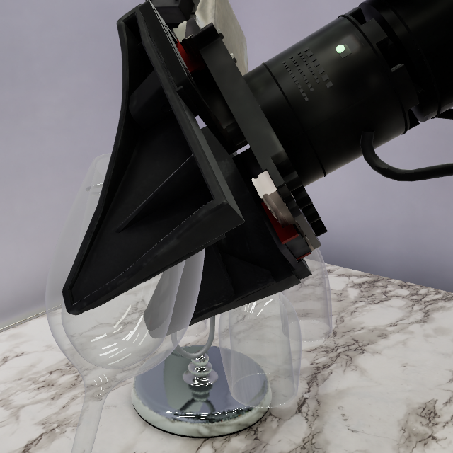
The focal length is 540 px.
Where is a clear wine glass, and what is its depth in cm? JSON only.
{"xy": [259, 331], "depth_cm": 43.1}
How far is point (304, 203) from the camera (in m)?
0.22
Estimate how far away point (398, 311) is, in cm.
76.2
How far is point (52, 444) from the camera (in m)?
0.52
